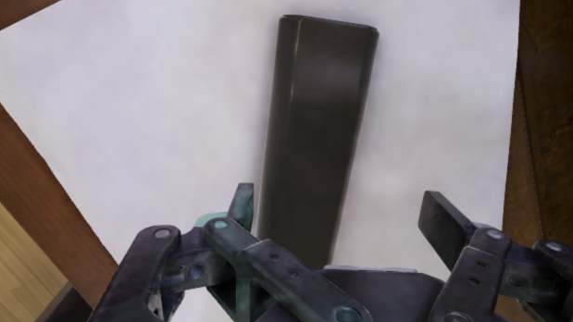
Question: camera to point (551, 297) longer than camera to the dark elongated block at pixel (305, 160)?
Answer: No.

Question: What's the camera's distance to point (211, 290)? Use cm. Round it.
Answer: It's roughly 12 cm from the lens.

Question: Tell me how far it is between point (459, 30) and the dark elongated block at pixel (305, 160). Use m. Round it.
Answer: Approximately 0.11 m.

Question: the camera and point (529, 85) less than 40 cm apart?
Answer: Yes.

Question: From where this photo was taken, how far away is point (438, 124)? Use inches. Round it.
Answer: 8 in from the camera.

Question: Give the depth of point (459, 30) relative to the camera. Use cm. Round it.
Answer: That's 18 cm.

